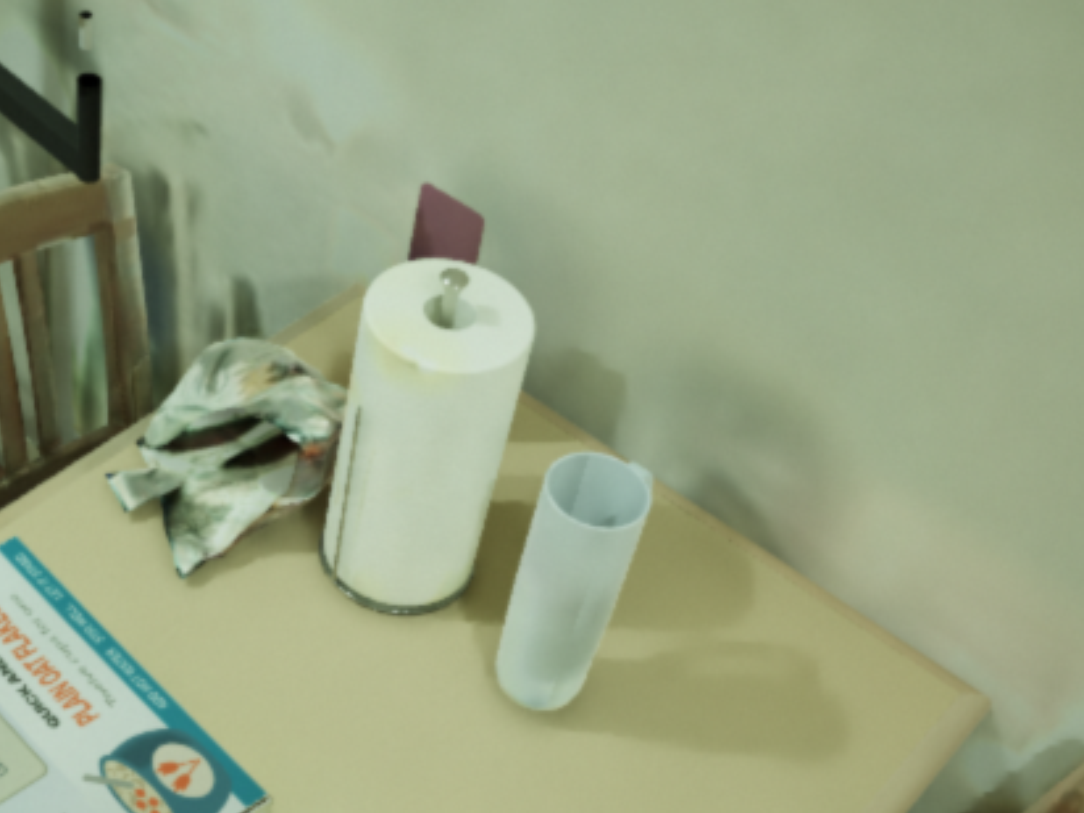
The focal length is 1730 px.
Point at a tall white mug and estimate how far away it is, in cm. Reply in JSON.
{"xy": [564, 580], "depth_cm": 131.9}
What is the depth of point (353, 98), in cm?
170.6
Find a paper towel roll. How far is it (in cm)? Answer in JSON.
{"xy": [401, 535], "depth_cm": 144.4}
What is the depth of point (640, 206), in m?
1.53
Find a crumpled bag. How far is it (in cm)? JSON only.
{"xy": [222, 451], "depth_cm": 162.3}
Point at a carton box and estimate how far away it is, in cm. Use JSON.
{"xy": [6, 685], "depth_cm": 118.4}
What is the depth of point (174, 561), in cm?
150.8
